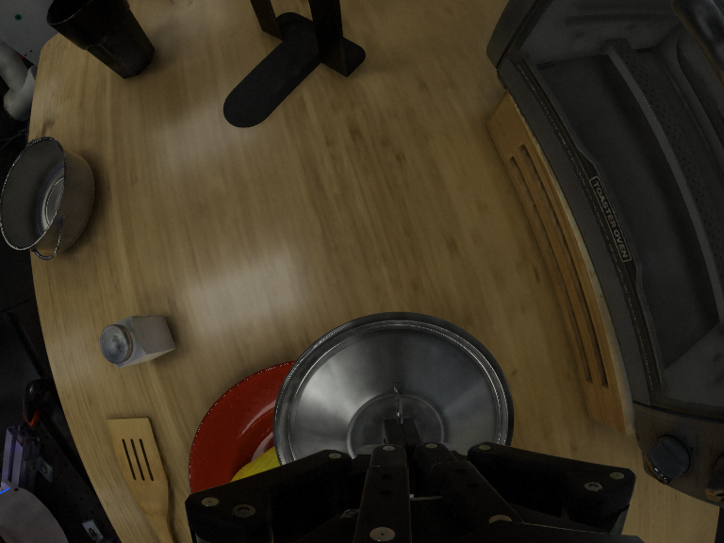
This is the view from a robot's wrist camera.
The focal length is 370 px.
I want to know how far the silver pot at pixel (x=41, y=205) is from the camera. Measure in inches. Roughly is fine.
12
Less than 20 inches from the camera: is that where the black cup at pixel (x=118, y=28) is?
Yes.
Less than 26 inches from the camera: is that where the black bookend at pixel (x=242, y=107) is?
Yes.
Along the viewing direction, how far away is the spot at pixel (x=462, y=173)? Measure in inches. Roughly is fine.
12
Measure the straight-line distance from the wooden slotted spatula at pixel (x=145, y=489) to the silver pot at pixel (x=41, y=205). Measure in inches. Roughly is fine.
13
